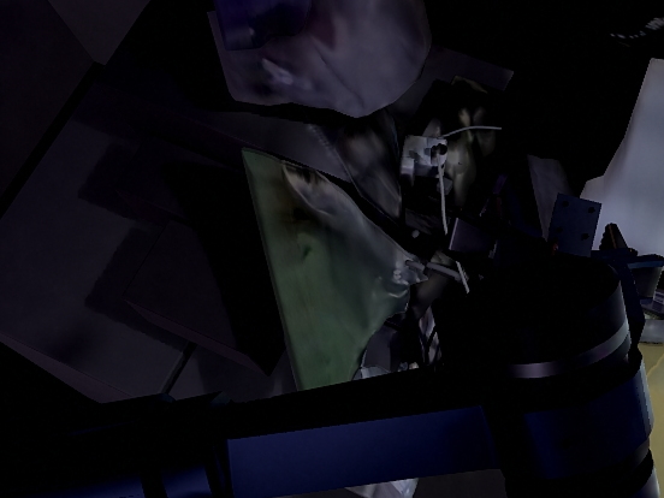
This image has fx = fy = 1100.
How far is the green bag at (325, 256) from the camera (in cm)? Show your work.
Real span ~ 15.4 cm
Edge pixels: (269, 270), (394, 240)
Span in pixels = sqrt((394 - 269)**2 + (270 - 240)**2) = 129 px
Distance from the camera = focal length * real span / span in pixels = 1100 * 15.4 / 129 = 131.3 cm
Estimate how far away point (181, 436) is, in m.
0.444
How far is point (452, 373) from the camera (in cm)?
44.0
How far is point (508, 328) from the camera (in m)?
0.406
